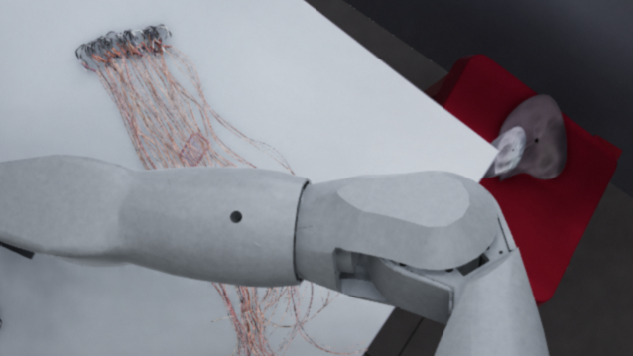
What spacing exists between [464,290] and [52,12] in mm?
659

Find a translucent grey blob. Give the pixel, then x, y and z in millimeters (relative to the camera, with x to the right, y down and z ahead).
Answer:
(536, 134), at (334, -66, 1502)

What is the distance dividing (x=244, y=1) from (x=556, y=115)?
1.836 ft

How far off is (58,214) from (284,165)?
37.6 cm

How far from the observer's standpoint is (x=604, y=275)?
1.989 metres

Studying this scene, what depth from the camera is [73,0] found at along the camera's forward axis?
1191 mm

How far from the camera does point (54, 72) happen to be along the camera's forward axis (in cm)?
117.9

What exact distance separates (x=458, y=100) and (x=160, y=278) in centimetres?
59.6

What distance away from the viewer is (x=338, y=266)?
857 millimetres

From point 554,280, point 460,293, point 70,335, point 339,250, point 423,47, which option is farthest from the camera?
point 423,47

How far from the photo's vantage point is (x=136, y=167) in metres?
1.177

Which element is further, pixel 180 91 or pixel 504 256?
pixel 180 91

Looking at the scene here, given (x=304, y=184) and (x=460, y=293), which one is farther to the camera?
(x=304, y=184)

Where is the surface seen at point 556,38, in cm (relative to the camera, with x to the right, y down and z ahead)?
(37.7, -22.0, 155.1)

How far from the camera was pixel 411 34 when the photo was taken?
6.348ft

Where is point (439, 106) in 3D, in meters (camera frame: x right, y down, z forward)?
(0.151, -0.088, 1.220)

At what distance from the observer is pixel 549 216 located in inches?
60.16

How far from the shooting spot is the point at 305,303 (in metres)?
1.178
